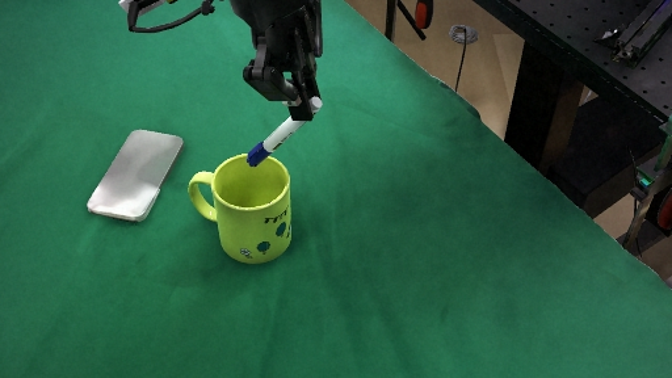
The silver smartphone at x=147, y=158 lies at roughly 1056 mm from the camera.
A string stretched from the surface at x=112, y=297 to the surface at x=64, y=59 would measure 444 mm.
Measured from the camera, the yellow green mug at x=248, y=197 is 989 mm away.
Of the surface at x=64, y=59 and the surface at x=313, y=97, the camera is farther from the surface at x=64, y=59.
